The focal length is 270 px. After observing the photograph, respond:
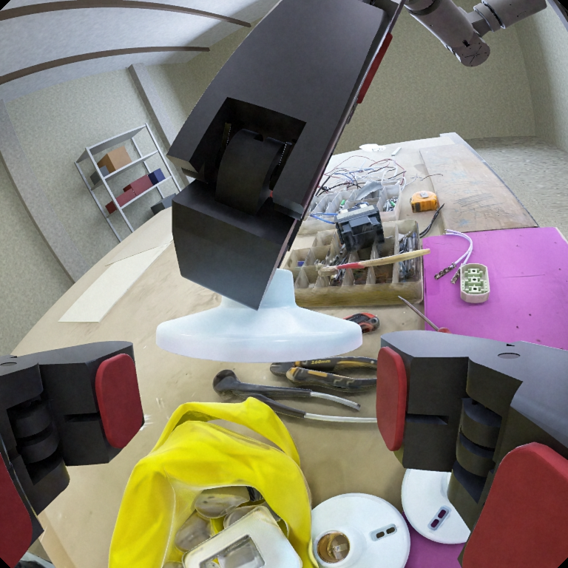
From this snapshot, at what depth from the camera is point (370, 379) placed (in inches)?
11.72

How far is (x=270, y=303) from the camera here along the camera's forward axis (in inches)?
5.24

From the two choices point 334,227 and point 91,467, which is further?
point 334,227

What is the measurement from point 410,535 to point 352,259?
1.372 feet

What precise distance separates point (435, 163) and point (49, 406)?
1.037 m

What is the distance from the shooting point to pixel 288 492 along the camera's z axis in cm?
17.2

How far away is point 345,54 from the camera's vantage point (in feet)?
0.199

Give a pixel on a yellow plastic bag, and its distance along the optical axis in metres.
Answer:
(208, 454), 0.159 metres

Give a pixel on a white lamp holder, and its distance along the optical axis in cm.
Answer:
[254, 332], 10.2 cm

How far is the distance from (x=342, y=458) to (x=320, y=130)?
299mm

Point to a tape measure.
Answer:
(429, 204)

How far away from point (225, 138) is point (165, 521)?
241 mm

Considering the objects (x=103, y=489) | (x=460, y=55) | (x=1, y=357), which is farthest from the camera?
(x=460, y=55)

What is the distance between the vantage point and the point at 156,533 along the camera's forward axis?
0.410 feet

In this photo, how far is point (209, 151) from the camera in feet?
0.233

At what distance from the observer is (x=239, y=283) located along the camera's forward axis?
0.101m

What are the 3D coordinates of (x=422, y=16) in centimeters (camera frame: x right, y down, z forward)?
(20.4, -39.2, 22.1)

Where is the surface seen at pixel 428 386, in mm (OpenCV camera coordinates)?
(40, 28, 64)

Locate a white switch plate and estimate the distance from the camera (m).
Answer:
(257, 523), 0.164 m

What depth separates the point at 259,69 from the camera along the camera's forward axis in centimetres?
6.1

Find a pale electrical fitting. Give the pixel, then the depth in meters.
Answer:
(475, 292), 0.308 meters

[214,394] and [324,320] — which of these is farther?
[214,394]
